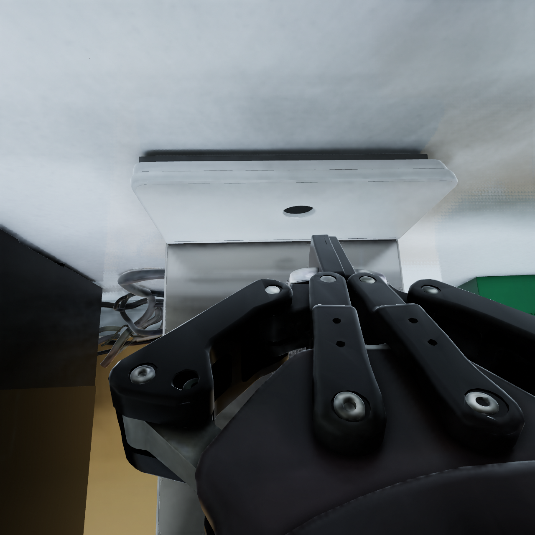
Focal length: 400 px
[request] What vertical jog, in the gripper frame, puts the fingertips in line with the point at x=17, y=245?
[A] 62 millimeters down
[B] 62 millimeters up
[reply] [A] 62 millimeters down
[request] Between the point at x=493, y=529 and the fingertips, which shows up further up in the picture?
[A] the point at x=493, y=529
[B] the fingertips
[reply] [B] the fingertips
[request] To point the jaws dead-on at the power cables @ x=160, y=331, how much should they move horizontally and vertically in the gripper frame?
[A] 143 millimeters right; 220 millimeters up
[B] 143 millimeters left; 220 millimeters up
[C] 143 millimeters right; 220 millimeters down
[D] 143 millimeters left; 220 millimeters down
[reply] [D] 143 millimeters left; 220 millimeters down
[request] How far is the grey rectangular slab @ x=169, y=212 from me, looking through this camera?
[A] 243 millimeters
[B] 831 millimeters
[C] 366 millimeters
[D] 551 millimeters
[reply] [A] 243 millimeters
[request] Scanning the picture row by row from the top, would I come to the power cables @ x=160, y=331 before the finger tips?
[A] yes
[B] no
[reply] [B] no
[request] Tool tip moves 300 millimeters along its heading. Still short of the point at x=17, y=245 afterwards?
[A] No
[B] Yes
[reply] [A] No
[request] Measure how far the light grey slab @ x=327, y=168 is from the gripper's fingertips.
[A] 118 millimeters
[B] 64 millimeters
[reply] [B] 64 millimeters
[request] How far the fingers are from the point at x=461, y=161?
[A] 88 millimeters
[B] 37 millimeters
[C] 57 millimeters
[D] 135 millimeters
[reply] [D] 135 millimeters
